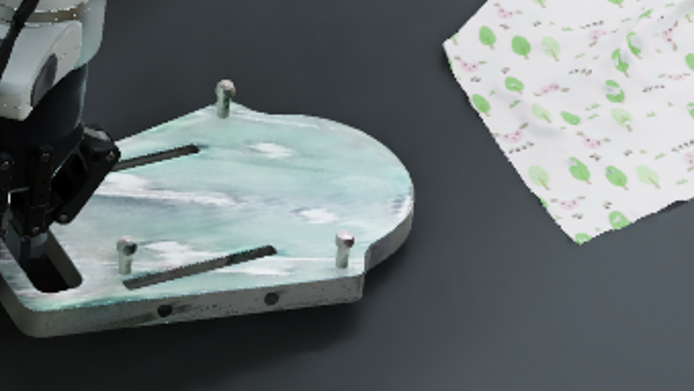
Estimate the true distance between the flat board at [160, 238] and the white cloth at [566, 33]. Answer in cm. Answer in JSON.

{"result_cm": 35}

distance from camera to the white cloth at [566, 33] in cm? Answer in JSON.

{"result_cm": 234}

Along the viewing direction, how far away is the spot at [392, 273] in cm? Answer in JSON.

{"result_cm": 218}

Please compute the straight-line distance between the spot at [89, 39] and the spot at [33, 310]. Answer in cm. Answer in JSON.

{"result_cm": 18}

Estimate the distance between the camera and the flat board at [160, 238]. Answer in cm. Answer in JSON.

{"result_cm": 214}

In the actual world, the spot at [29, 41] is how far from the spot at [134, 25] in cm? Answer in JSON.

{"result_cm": 42}

